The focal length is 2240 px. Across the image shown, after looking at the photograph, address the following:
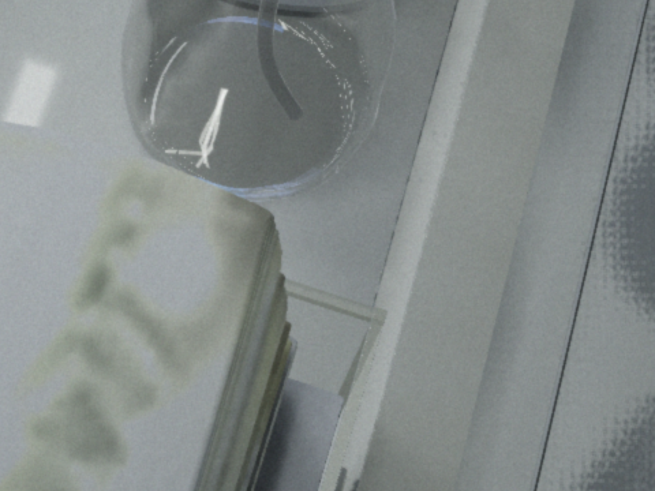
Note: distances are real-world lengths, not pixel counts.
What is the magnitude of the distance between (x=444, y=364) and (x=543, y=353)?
0.08m

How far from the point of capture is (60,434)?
0.34m

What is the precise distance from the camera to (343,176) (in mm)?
599

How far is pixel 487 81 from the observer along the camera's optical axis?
0.50 metres

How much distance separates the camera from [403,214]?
22.78 inches

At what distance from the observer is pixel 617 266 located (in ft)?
1.11

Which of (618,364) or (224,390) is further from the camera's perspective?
(224,390)

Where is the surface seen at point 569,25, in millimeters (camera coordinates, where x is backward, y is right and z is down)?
(-505, 55, -50)

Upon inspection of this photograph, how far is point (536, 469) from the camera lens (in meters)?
0.35

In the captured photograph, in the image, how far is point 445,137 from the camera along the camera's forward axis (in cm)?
51.0

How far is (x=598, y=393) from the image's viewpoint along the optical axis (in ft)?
1.05

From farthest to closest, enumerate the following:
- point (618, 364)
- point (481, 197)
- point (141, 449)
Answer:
point (481, 197), point (141, 449), point (618, 364)

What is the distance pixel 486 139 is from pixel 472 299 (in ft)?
0.13

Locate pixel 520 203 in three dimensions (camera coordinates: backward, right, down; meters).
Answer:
(-0.487, 0.042, -0.009)

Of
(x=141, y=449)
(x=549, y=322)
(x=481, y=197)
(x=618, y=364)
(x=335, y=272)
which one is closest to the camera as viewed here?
(x=618, y=364)

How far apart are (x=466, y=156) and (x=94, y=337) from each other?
6.18 inches

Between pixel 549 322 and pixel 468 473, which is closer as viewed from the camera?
pixel 549 322

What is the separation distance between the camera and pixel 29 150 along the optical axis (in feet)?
1.20

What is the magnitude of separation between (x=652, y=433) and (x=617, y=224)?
0.08 metres

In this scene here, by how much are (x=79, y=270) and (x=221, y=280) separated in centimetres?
2.3

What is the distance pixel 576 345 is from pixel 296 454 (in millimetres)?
94

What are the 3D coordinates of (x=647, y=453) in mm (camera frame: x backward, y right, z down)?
(-273, 39, 25)

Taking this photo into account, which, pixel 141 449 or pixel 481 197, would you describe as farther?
pixel 481 197
